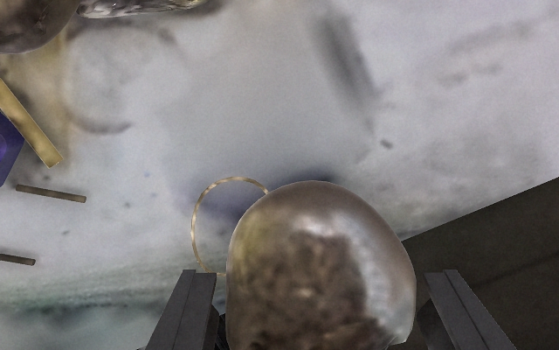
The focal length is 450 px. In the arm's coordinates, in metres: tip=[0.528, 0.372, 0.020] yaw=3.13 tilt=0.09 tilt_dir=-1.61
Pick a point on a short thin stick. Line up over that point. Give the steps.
Short thin stick: at (54, 192)
Going straight down, the gripper lands at: (312, 254)
Offset right in the image ≈ -0.106 m
Offset up in the image ≈ 0.029 m
Image right, in the arm's axes = (cos(yaw), sin(yaw)) = (cos(3.13), sin(3.13)) = (-1.000, 0.012)
Image up, in the arm's axes = (-sin(yaw), cos(yaw)) = (-0.012, -1.000)
Move = offset right * image right + offset up * image up = -0.106 * (-1.000, 0.012) + 0.029 * (-0.012, -1.000) = (0.106, -0.030) m
Target = tip + move = (0.528, 0.372) + (0.106, -0.030) = (0.634, 0.342) m
Length of the move = sqrt(0.106^2 + (-0.030)^2) = 0.110 m
Lined up before the move (within 0.02 m)? 0.110 >= 0.02, so no
